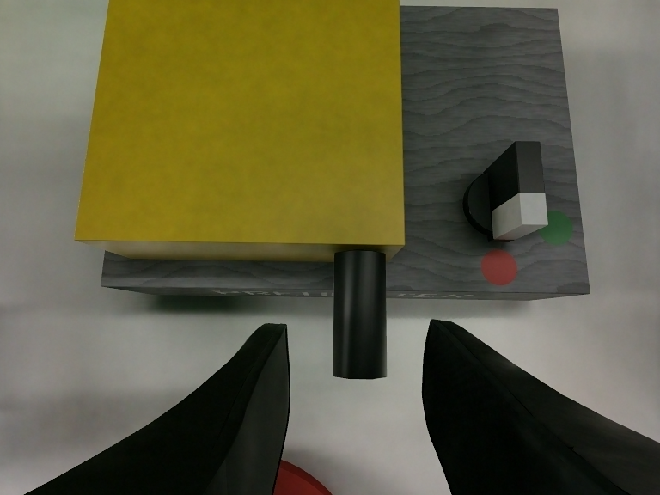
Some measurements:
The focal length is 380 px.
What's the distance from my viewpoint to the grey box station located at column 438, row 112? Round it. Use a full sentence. The grey box station located at column 438, row 112 has a depth from the camera of 6 inches.
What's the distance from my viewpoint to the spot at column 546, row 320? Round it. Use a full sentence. The spot at column 546, row 320 has a depth from the camera of 7 inches.
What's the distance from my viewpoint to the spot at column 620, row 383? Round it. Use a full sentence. The spot at column 620, row 383 has a depth from the camera of 7 inches.
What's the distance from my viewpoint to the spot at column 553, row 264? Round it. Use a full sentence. The spot at column 553, row 264 has a depth from the camera of 5 inches.
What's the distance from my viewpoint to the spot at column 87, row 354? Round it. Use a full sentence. The spot at column 87, row 354 has a depth from the camera of 7 inches.
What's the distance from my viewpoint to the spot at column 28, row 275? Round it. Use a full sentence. The spot at column 28, row 275 has a depth from the camera of 7 inches.
